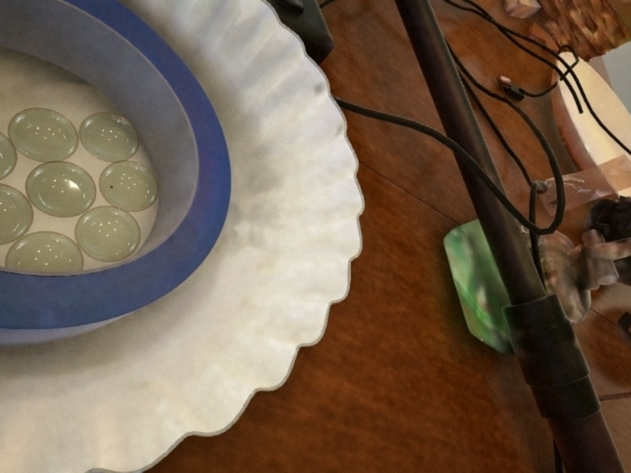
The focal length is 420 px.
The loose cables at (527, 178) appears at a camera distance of 12.5 in.
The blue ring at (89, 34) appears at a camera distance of 5.3 in.
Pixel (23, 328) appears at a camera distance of 3.7 in.
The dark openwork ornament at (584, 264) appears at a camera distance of 10.4 in.
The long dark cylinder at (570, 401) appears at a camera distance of 7.7 in.
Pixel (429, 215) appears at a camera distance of 9.9 in.
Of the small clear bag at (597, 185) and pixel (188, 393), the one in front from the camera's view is pixel (188, 393).
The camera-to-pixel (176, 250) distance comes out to 4.9 in.
